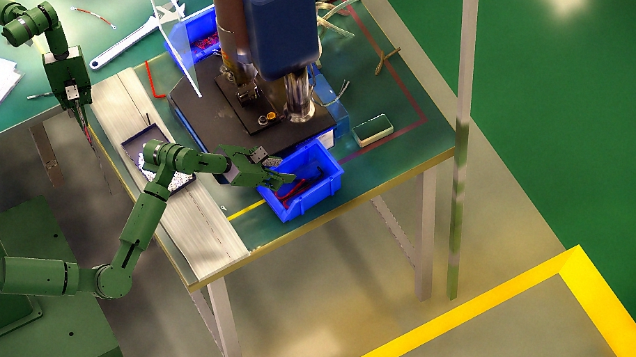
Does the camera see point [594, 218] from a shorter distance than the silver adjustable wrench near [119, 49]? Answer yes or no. No
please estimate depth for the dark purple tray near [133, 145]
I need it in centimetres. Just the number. 356
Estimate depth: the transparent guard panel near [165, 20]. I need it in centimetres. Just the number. 336
